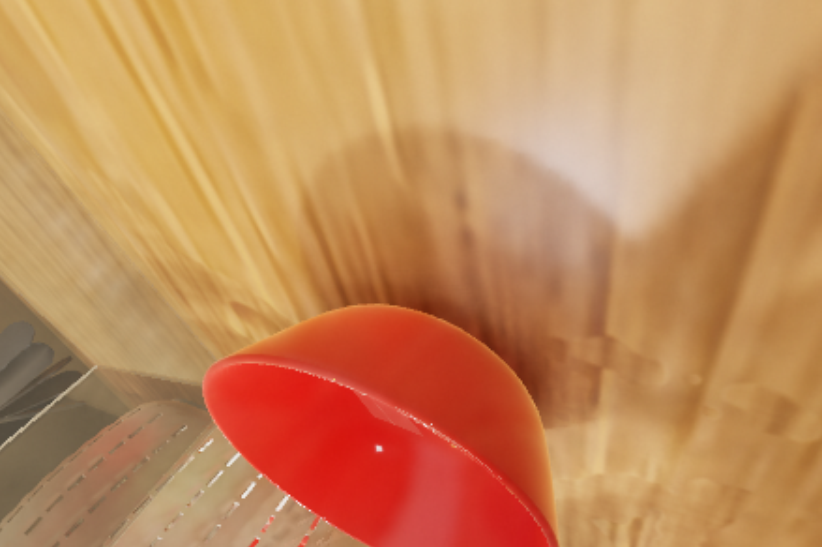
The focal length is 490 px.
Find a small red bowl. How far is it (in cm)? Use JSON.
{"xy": [384, 474], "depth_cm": 14.7}
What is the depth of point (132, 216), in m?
0.14
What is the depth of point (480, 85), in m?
0.08
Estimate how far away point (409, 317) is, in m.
0.10
